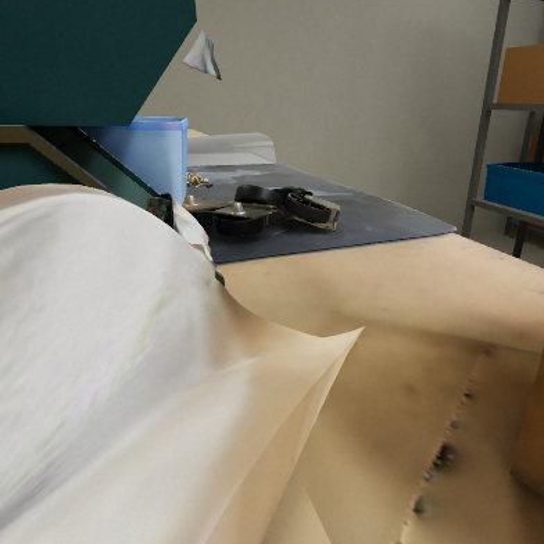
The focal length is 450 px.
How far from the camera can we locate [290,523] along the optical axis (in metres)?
0.059

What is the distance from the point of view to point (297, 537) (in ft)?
0.186

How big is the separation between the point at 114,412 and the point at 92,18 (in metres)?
0.140

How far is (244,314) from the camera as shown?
0.115m

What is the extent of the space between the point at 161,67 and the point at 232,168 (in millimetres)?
761

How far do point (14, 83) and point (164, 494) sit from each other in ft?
0.537

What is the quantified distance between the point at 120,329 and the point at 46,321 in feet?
0.046

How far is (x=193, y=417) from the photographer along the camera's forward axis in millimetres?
53

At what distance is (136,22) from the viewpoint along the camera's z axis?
0.550 feet

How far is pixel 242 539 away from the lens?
41mm

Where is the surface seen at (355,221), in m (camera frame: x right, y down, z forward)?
(0.098, -0.055, 0.523)

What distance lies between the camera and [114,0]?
0.539 feet

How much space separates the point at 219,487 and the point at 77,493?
1.8cm

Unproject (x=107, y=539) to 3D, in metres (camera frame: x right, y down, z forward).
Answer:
(-0.012, 0.020, 0.033)

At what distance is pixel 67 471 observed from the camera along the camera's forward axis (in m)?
0.056

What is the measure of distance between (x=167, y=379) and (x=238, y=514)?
4.9 centimetres

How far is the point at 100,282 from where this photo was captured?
0.073 m

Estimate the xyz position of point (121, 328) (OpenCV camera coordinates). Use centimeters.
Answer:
(-2.4, 1.0, 7.5)
